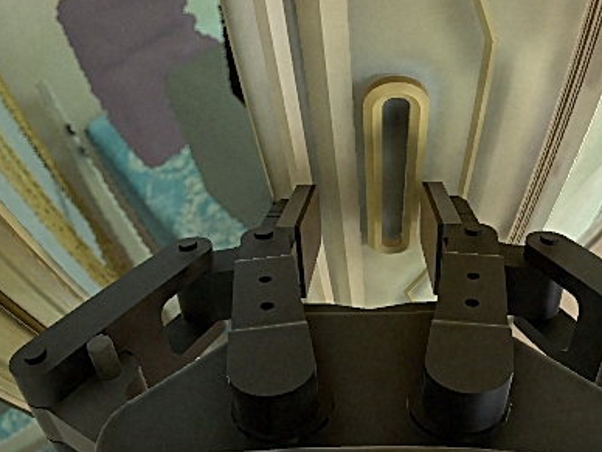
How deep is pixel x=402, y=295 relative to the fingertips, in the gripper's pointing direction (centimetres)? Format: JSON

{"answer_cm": 5.4}

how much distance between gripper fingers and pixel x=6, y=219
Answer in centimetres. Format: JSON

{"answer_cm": 16.3}

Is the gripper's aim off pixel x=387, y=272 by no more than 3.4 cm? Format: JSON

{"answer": false}

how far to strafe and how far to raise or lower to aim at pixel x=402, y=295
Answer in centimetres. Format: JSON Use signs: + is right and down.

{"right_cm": 1.8, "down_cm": 6.6}

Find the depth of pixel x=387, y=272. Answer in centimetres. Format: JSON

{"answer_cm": 20.9}

